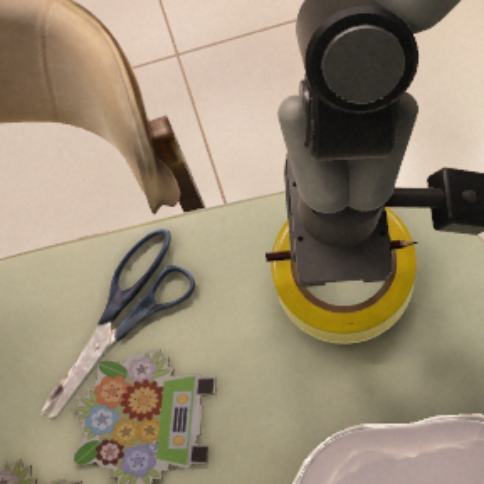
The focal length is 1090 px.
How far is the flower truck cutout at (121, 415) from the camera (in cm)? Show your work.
True size ≈ 9.9 cm
Edge pixels: (77, 415), (201, 415)
Apparent size = 201 - 77 = 124 px
Distance = focal length · true size / apparent size = 1090 · 9.9 / 124 = 87.0 cm
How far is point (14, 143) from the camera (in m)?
1.74
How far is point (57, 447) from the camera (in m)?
0.87
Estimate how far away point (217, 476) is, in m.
0.87
